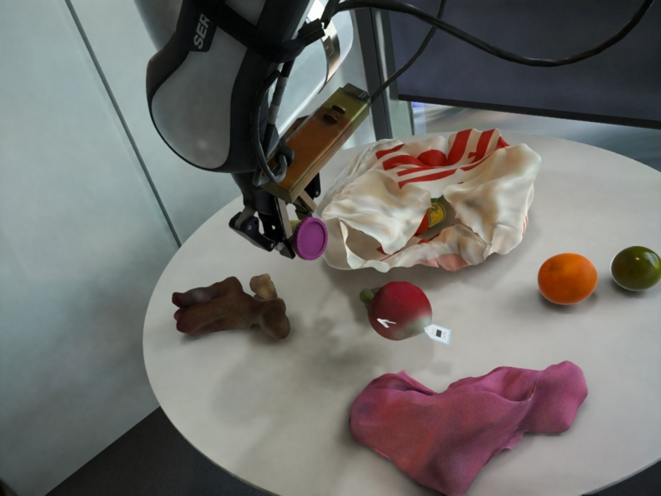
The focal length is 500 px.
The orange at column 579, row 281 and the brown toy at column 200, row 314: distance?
0.557 m.
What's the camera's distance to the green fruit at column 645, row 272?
0.668 m.
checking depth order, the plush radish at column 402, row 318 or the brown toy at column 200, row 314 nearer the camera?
The plush radish.
